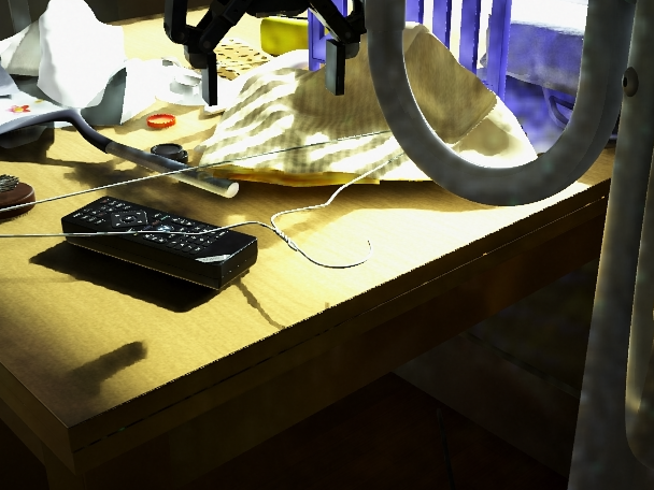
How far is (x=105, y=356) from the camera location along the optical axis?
59.6 cm

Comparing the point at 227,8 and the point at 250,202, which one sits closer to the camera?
the point at 227,8

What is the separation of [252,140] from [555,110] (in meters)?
0.352

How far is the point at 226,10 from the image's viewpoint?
0.590 meters

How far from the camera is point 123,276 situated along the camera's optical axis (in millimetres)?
693

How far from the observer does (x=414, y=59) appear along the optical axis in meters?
0.910

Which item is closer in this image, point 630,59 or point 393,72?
point 630,59

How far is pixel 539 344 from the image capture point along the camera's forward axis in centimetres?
156.2

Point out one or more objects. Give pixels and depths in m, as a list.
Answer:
- utensil (127, 155): 0.873 m
- white wire (116, 233): 0.699 m

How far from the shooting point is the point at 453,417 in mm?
1738

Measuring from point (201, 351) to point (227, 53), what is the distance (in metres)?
0.642

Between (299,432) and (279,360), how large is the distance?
109.8 centimetres

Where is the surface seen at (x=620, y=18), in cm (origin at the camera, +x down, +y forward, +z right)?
(-7.8, 30.9, 10.1)

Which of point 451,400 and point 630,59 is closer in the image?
point 630,59

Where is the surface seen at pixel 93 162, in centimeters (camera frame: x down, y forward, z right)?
(-8.2, 90.2, -23.3)

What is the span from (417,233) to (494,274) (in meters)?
0.110

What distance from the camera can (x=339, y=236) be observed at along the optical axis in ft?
2.472

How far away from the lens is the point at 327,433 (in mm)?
1696
